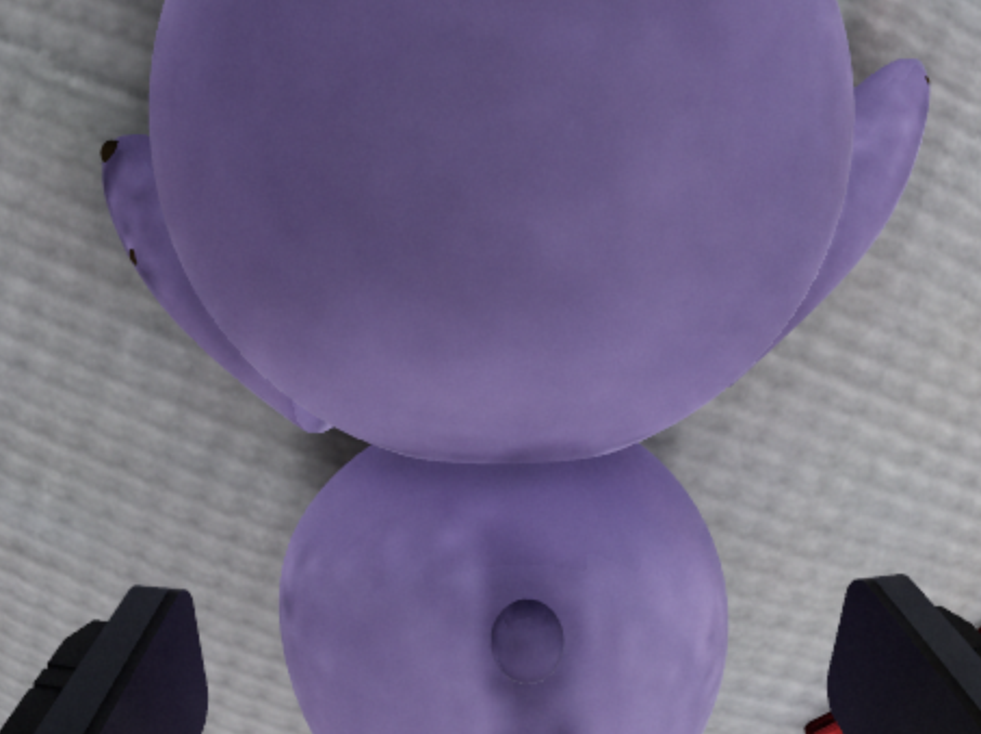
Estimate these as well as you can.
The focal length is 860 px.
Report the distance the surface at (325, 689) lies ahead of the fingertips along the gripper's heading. Close to 1.8 centimetres.
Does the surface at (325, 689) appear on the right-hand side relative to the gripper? No.
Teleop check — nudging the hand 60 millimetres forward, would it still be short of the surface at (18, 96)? Yes.
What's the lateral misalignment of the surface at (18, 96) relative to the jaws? Around 11.8 centimetres left.
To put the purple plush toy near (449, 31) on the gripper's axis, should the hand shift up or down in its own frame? You'd move up.
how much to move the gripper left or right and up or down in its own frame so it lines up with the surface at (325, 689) You'd move 3.1 centimetres left and 2.5 centimetres down.
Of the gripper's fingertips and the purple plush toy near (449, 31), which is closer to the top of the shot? The purple plush toy near (449, 31) is nearer the top of the shot than the gripper's fingertips.
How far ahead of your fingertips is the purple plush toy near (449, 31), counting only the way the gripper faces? Roughly 1.0 centimetres.
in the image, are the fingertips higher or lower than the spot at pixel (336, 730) The fingertips are higher in the image.
